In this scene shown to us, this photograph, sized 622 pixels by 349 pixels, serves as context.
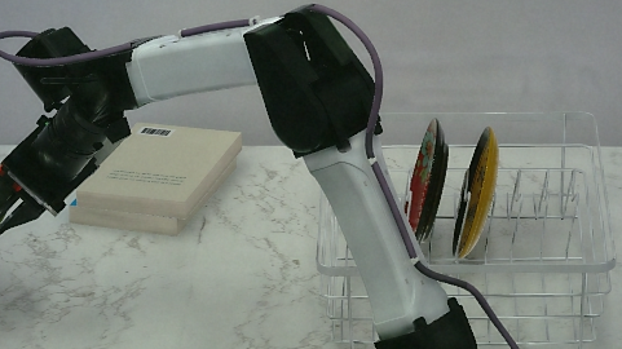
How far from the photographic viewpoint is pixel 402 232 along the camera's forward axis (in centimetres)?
323.0

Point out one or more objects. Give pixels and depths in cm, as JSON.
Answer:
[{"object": "white dish rack", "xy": [525, 269], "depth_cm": 345.0}]

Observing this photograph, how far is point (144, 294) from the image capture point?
3673mm

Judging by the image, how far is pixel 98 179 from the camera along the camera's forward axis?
3847mm

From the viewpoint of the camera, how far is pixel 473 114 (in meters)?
3.812

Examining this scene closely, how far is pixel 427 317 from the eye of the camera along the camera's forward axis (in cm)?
323.5

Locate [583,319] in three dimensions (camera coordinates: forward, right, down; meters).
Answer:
(3.596, 0.289, 0.154)

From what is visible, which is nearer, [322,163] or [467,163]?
[322,163]

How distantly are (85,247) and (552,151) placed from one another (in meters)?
0.587

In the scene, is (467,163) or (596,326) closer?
(596,326)

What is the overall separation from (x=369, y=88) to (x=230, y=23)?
0.493 ft

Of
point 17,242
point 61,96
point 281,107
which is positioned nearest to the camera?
point 281,107

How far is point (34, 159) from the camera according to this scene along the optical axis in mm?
3475

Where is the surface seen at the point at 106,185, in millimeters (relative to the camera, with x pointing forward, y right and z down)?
(3830, -230, 12)

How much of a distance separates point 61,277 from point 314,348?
331 millimetres

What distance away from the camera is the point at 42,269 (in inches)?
146.99

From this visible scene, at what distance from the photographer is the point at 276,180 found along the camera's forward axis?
3.939 meters

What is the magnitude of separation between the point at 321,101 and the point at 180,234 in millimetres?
645
